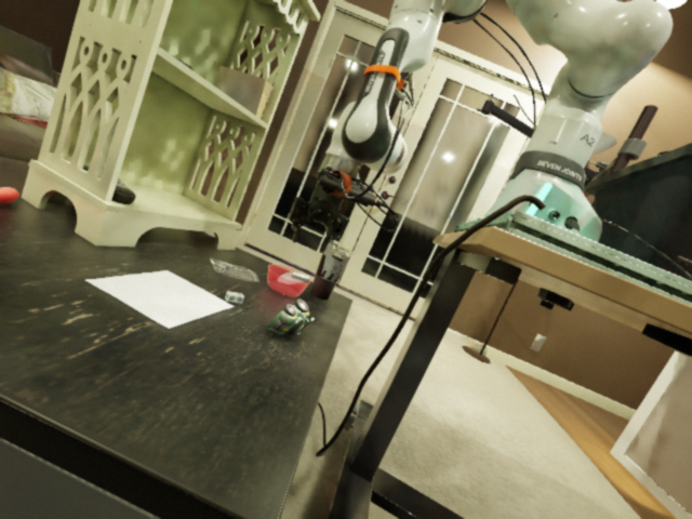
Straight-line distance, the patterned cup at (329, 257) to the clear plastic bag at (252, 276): 21 cm.
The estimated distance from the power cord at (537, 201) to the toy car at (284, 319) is 43 cm.
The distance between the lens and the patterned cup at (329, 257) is 88 cm.
